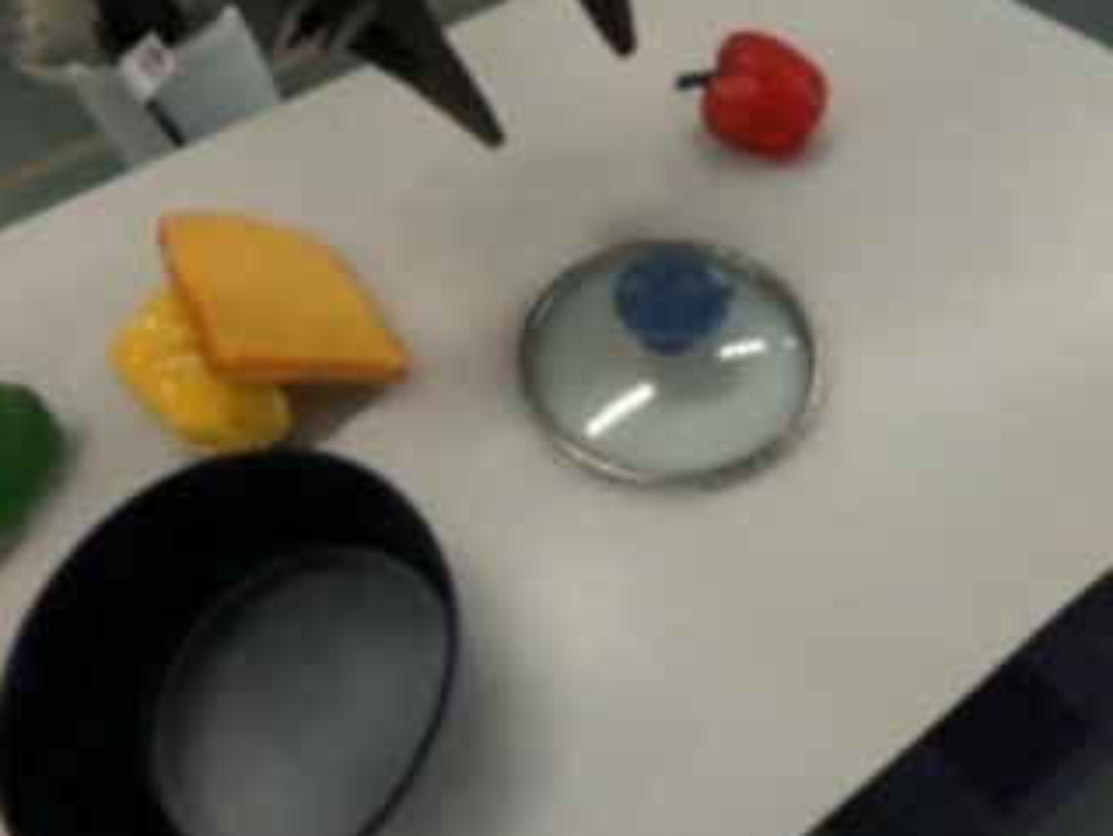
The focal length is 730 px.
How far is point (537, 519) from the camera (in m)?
0.380
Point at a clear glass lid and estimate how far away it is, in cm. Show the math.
Position in the image: (649, 334)
Endpoints: (518, 363), (822, 363)
Size in pixels = 822 − 518 = 304 px
Real size ≈ 17.0 cm
Depth = focal length × real size / size in pixels = 730 × 17.0 / 304 = 40.8 cm
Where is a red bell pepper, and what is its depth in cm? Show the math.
Position in the image: (747, 96)
Endpoints: (720, 49), (802, 150)
Size in pixels = √((802 − 720)² + (150 − 49)²) = 130 px
Real size ≈ 8.4 cm
Depth = focal length × real size / size in pixels = 730 × 8.4 / 130 = 47.2 cm
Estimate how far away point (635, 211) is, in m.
0.487
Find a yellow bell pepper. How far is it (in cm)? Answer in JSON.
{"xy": [201, 418], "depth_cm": 37.1}
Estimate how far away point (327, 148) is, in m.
0.542
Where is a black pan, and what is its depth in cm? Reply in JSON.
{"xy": [257, 694], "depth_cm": 34.3}
